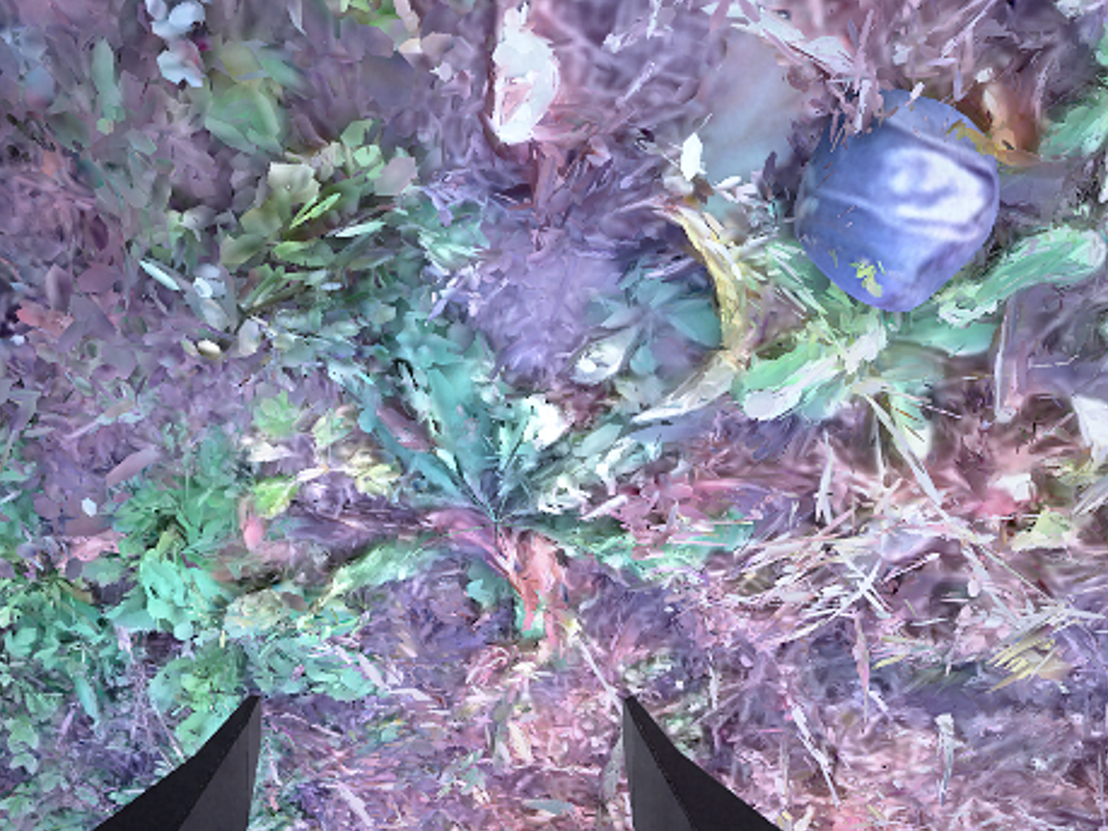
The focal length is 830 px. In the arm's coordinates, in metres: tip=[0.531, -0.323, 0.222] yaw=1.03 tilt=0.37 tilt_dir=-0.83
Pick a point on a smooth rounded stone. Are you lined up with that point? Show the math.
Smooth rounded stone: at (932, 199)
Where the gripper would land: (504, 337)
Error right in the image ~ 0.188 m
Error up in the image ~ 0.087 m
Image right, in the arm's axes = (cos(yaw), sin(yaw)) = (cos(1.03), sin(1.03)) = (0.515, 0.857)
Image up, in the arm's axes = (-sin(yaw), cos(yaw)) = (-0.857, 0.515)
Move = error right * image right + error up * image up = 0.188 * (0.515, 0.857) + 0.087 * (-0.857, 0.515) = (0.022, 0.206) m
Target = tip + move = (0.531, -0.323) + (0.022, 0.206) = (0.553, -0.117) m
Length of the move = sqrt(0.022**2 + 0.206**2) = 0.207 m
Lined up (within 0.02 m)? 0.207 >= 0.02, so no
